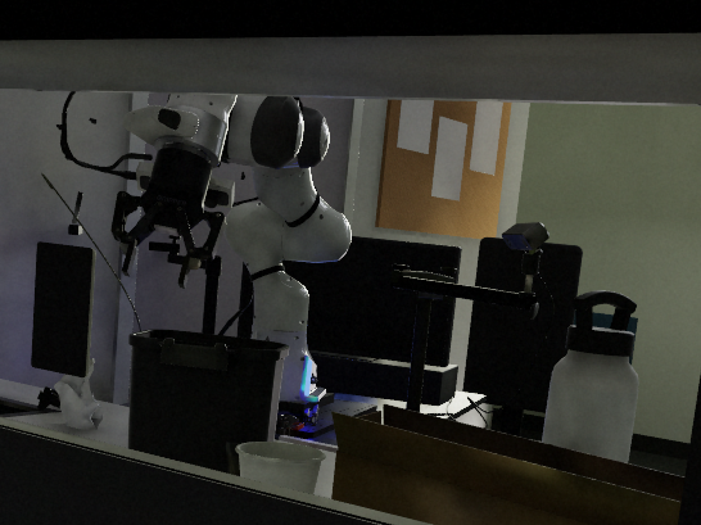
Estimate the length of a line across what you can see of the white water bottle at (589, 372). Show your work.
Real size ~ 8.7 cm
Endpoints: (553, 367), (637, 379)
Size in the image = sqrt((637 - 553)**2 + (379 - 367)**2) = 85 px
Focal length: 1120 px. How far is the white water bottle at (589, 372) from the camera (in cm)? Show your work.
Depth = focal length * real size / size in the image = 1120 * 8.7 / 85 = 114.6 cm
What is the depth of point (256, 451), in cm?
108.4
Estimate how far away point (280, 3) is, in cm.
86.5
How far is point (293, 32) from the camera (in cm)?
86.1
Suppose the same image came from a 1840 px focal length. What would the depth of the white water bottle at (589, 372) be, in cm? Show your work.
Depth = focal length * real size / size in the image = 1840 * 8.7 / 85 = 188.3 cm
